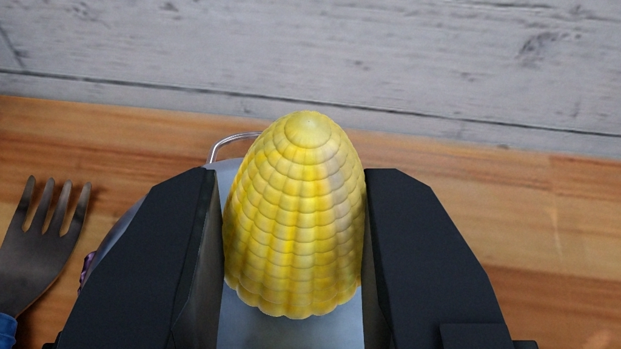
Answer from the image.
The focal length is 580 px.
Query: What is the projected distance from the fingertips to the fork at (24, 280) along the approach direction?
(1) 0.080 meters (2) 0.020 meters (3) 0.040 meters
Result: 3
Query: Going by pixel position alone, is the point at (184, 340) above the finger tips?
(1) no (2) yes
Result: 1
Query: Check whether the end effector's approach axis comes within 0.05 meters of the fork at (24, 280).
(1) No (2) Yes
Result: 1
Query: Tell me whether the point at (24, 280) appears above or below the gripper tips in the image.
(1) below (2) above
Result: 1
